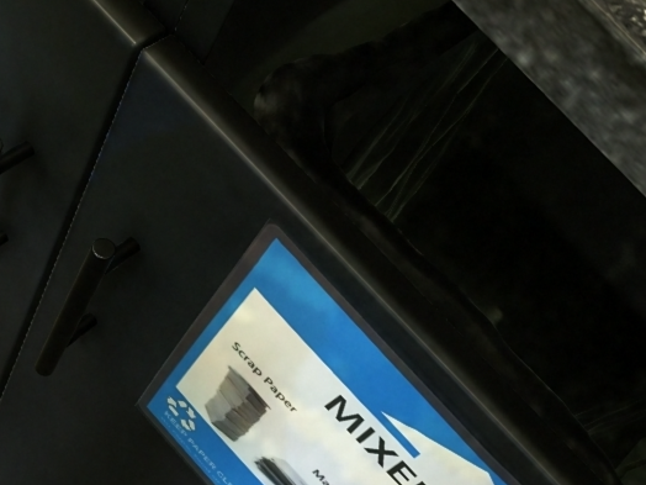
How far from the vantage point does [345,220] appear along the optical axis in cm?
44.2

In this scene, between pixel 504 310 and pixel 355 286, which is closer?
pixel 355 286

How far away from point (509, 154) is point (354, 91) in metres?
0.34

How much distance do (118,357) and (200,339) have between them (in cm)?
10.0

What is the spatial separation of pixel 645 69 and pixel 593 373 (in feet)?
2.13

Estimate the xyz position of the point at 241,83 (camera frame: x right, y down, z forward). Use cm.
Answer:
(-4.2, -8.2, 52.3)

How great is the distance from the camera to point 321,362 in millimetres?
473

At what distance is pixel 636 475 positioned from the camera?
2.166 ft

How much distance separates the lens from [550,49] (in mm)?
297

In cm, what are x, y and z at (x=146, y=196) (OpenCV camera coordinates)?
(-8.7, -2.2, 50.1)

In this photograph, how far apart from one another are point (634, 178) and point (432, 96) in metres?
0.35

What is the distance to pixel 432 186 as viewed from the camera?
90.4 centimetres

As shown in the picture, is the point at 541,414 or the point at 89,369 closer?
the point at 541,414

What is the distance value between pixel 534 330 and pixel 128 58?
1.885 ft

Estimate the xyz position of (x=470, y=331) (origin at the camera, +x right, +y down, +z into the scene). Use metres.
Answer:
(0.068, 0.041, 0.465)

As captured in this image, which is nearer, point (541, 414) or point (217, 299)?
point (541, 414)

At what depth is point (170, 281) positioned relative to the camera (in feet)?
1.73

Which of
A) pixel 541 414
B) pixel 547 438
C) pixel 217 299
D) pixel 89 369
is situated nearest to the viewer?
pixel 547 438

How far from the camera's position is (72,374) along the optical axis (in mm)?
669

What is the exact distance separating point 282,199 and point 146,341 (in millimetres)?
184

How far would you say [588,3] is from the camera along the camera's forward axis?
0.923 ft

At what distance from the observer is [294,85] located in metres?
0.51

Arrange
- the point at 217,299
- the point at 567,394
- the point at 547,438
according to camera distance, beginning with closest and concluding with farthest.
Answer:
the point at 547,438 < the point at 217,299 < the point at 567,394
